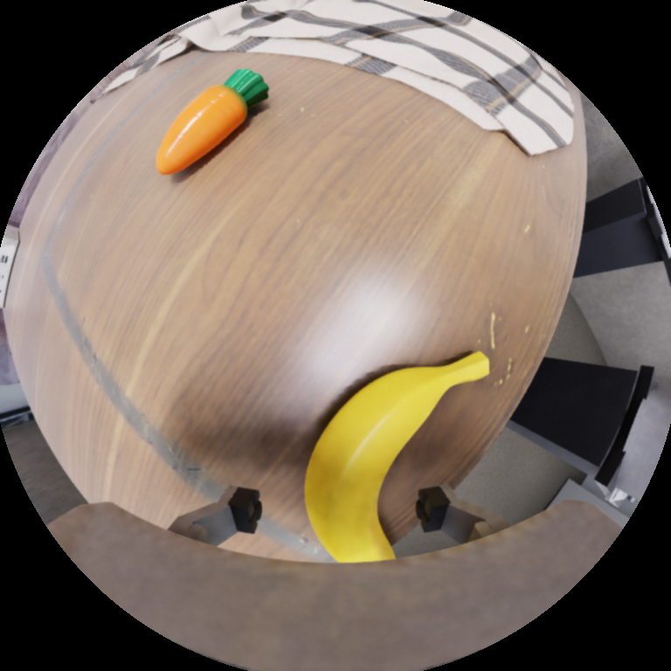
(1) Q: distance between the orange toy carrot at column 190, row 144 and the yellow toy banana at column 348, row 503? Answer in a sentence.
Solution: I get 20.6 centimetres.
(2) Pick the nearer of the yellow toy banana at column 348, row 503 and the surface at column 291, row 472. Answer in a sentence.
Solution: The yellow toy banana at column 348, row 503 sits closer.
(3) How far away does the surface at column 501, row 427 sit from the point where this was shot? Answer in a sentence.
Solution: I'd say 12.1 centimetres.
